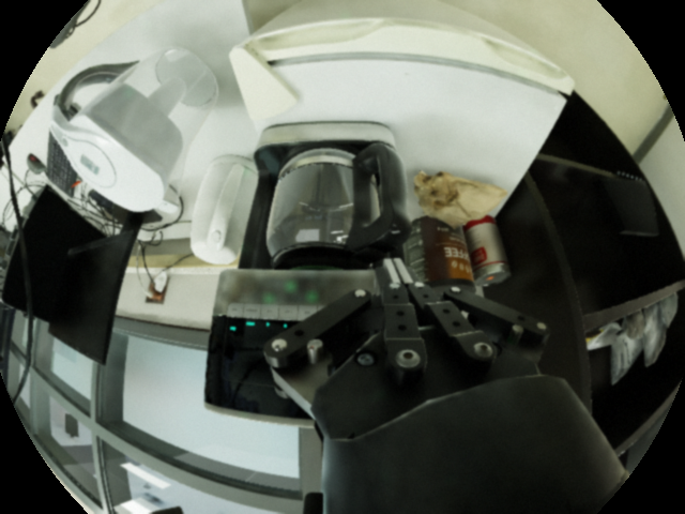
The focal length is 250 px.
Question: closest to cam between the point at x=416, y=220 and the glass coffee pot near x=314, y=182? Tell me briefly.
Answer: The closer one is the glass coffee pot near x=314, y=182.

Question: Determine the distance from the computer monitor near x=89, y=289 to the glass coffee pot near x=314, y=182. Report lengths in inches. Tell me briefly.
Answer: Somewhere around 27.6 in.

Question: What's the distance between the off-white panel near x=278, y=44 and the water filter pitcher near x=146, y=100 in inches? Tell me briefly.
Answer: That's roughly 7.3 in.

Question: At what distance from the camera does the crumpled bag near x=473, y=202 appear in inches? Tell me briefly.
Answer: I'd estimate 15.0 in.

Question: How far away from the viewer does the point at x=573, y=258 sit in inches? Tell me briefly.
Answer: It's roughly 24.6 in from the lens.

